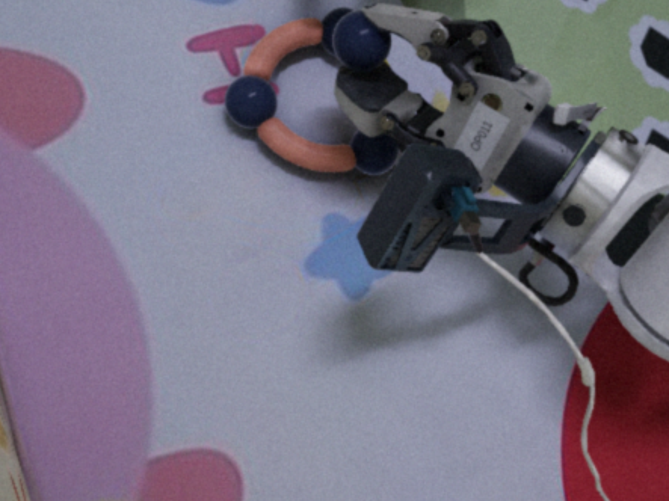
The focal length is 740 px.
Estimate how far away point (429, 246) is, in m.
0.37
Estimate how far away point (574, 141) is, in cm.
40.9
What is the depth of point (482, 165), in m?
0.43
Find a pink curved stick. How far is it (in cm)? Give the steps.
Location: (319, 157)
Endpoints: (256, 130), (354, 167)
Size in pixels = √((354 − 256)² + (167 − 130)²) = 105 px
True size ≈ 7.1 cm
Depth = focal length × true size ÷ size in pixels = 740 × 7.1 ÷ 105 = 50.0 cm
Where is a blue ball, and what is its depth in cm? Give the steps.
Location: (348, 36)
Endpoints: (336, 25), (383, 62)
Size in pixels = √((383 − 336)² + (62 − 25)²) = 60 px
True size ≈ 3.4 cm
Depth = focal length × true size ÷ size in pixels = 740 × 3.4 ÷ 60 = 41.9 cm
